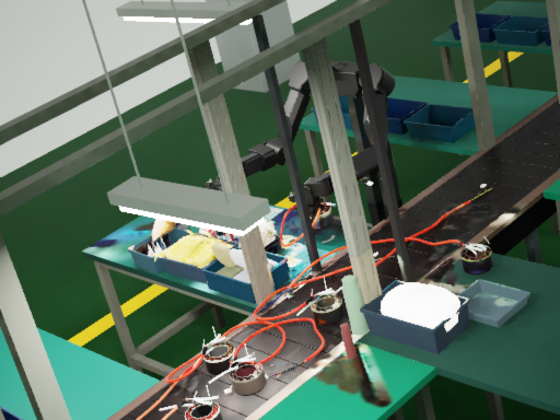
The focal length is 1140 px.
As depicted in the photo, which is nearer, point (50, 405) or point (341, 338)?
point (50, 405)

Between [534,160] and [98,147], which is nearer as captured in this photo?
[98,147]

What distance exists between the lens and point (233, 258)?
4507 mm

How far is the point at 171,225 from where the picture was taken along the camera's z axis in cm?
497.6

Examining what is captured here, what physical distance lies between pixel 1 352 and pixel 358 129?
6.116ft

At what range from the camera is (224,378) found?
13.135ft

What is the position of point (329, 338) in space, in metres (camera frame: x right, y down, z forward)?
(0.179, 0.462, 4.083)

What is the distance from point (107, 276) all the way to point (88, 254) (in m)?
0.146

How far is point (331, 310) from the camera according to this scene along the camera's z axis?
4.127 meters

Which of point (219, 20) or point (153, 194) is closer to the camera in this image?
point (153, 194)

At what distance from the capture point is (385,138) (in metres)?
4.744

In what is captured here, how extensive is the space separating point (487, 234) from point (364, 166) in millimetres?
569

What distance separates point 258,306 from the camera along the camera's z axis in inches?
169.89

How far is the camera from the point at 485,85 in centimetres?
510.2

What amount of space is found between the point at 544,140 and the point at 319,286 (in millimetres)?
1406

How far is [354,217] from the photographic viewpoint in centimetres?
389.6

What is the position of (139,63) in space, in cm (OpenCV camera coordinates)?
(-46.4, -48.3, 375.2)
